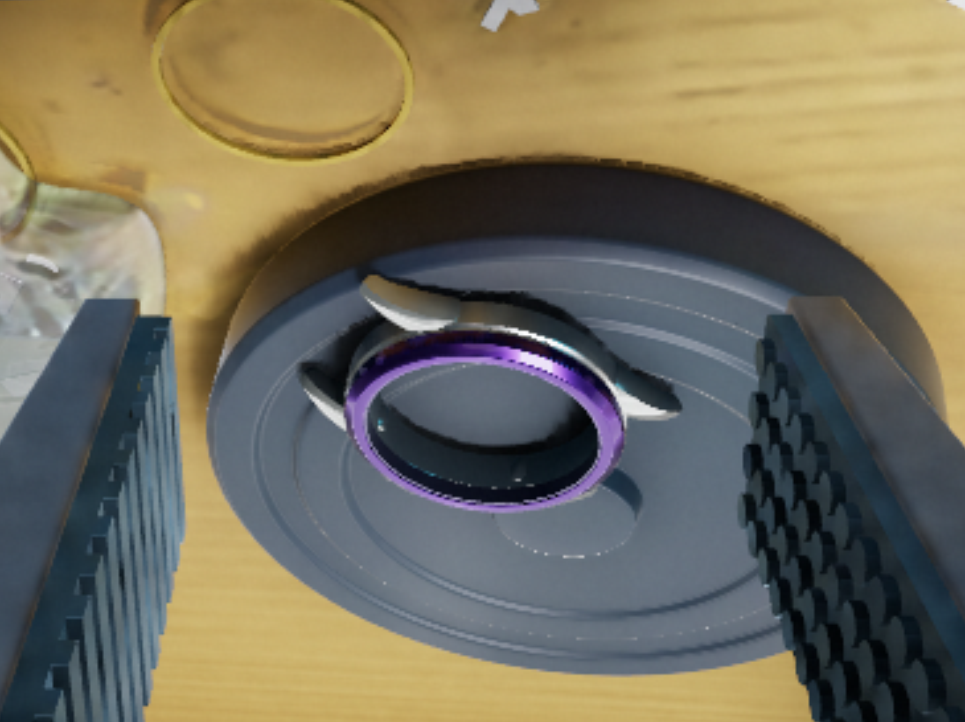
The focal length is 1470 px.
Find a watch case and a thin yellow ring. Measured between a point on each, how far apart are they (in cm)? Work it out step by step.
Watch case: pixel (445, 474), depth ~ 21.6 cm
Thin yellow ring: pixel (368, 14), depth ~ 18.4 cm
Difference across the image ~ 6.3 cm
Depth difference = 21.6 - 18.4 = 3.2 cm
Total distance = sqrt(difference across the image**2 + depth difference**2) = sqrt(6.3**2 + 3.2**2) = 7.1 cm
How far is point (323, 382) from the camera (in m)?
0.210
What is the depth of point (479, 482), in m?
0.216
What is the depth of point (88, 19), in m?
0.195
